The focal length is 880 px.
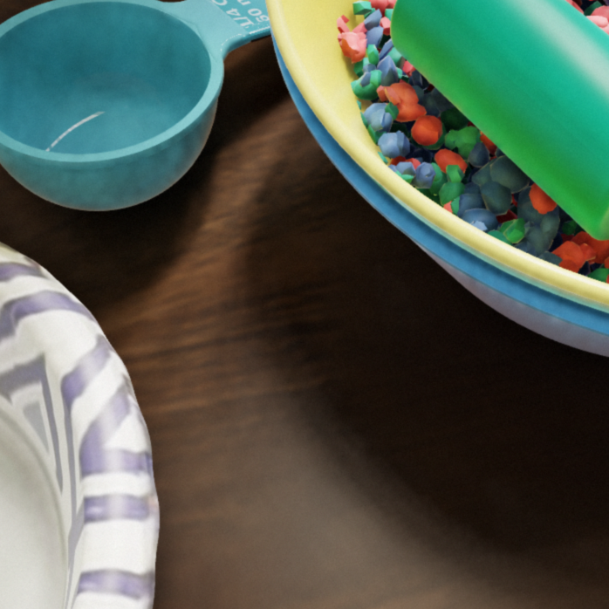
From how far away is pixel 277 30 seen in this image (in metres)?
0.16

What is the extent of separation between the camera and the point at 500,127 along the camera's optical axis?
0.16 metres

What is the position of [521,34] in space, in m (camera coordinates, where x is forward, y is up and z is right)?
(0.157, 0.049, 0.039)

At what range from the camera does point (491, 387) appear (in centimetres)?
20.3

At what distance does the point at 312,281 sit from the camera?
0.22m

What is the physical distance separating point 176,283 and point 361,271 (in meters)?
0.05

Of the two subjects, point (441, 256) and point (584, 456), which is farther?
point (584, 456)

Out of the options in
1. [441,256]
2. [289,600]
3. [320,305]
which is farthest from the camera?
[320,305]

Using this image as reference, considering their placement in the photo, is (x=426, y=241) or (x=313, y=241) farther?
(x=313, y=241)

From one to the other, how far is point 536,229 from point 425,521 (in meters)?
0.07

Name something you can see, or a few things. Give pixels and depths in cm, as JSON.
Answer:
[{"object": "green cylinder block", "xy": [549, 54], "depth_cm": 15.4}, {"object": "blue bowl", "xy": [531, 313], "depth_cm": 15.3}, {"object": "turquoise scoop", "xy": [93, 84], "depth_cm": 24.3}]

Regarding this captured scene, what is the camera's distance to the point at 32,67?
0.763 feet

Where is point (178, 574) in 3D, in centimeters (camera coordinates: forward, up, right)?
(18.9, -5.7, -2.7)

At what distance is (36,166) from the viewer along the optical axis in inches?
7.88

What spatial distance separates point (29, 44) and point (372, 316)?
0.379 feet

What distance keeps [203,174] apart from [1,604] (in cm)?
11.6

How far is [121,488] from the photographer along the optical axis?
15.5cm

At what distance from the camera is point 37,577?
0.621 ft
